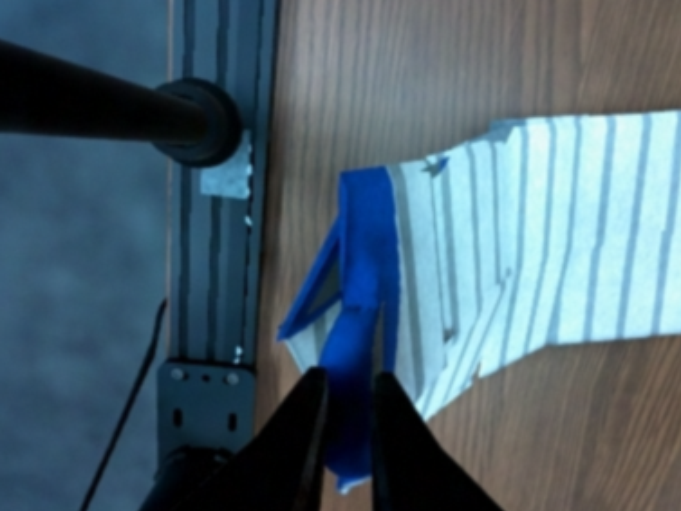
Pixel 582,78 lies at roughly 10 inches from the camera.
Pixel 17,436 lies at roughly 49 inches from the camera.
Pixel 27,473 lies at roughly 50 inches from the camera.
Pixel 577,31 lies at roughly 10 inches from the camera.
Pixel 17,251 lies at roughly 43 inches from the camera.
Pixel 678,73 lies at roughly 10 inches from the camera.
